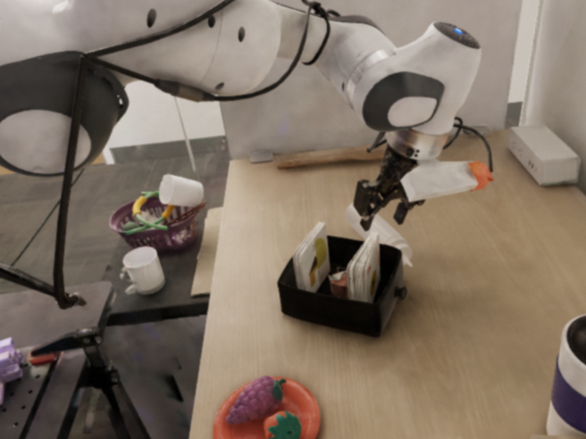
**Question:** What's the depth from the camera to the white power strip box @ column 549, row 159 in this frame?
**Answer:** 97.3 cm.

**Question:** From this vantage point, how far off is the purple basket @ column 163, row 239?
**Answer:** 121.4 cm.

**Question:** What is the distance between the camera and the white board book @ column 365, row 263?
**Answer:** 70.3 cm.

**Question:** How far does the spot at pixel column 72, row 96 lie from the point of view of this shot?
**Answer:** 40.3 cm.

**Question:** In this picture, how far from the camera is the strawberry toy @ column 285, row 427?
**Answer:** 57.8 cm.

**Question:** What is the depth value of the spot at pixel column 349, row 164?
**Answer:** 116.6 cm.

